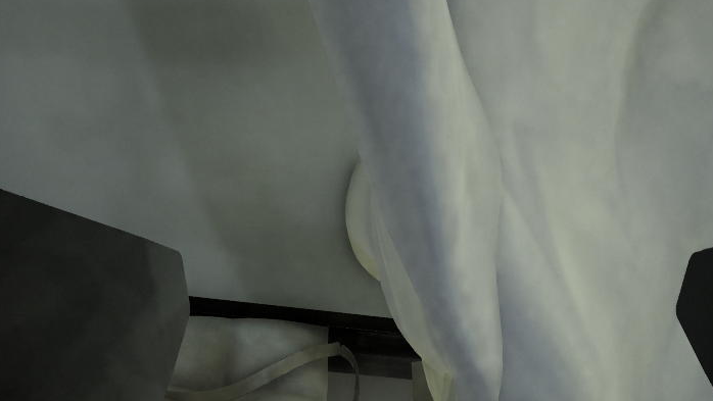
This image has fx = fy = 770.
Check if the spot at <2, 173> is closer to camera than the spot at <409, 80>. Return a boolean.
false

Between the spot at <191, 258> and the spot at <623, 400>, what's the distance? I need it in m. Reply in plain English.
Close to 0.318 m.

does the spot at <97, 313> sit further than 0.2 m away from the lens
Return a boolean.
false

Tell me: the spot at <623, 400> or the spot at <175, 245>, which is nearer the camera? Reply in plain English.
The spot at <623, 400> sits closer.

What depth does the camera see the spot at <265, 247> at? I need it in m. Reply in plain English.
It's 0.549 m away.

How far off is the spot at <191, 258> from whoever took this picture? I need it in m. Reply in plain English.
I'd say 0.550 m.

Now find how far the spot at <265, 247> is from the spot at <409, 80>. I need it in m. Reply in plain English.
~0.361 m

